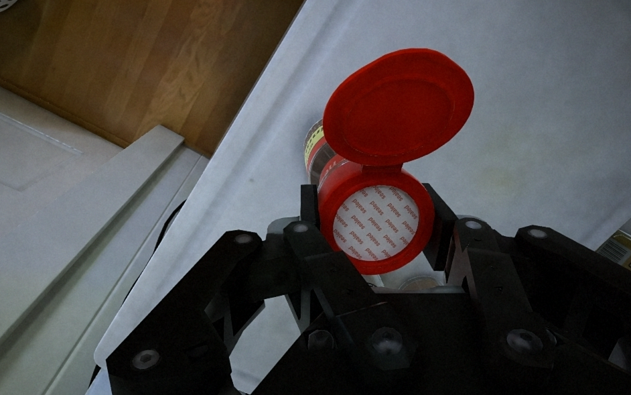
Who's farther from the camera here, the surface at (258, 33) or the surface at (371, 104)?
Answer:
the surface at (258, 33)
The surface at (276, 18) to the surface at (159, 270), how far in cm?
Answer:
98.8 cm
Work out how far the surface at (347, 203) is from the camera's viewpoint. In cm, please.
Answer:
13.9 cm
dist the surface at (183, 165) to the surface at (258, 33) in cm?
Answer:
43.9 cm
